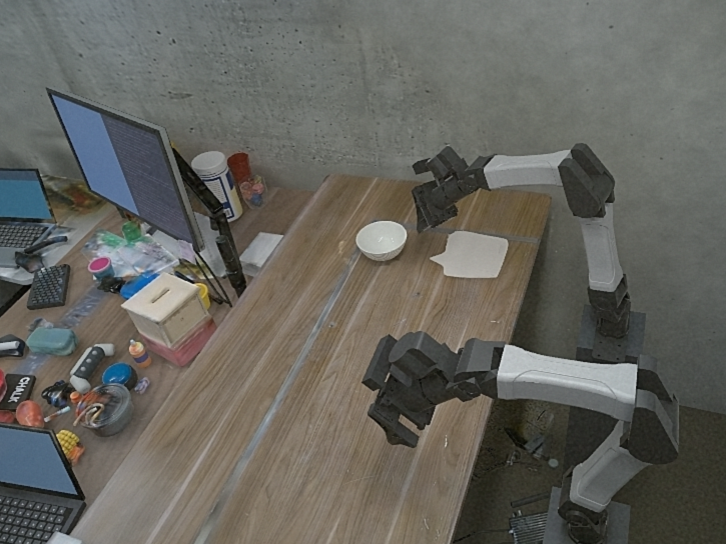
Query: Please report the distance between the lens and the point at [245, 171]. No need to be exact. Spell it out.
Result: seven feet
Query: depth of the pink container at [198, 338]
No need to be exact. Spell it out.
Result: six feet
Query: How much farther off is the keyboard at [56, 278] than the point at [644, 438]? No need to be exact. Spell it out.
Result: four feet
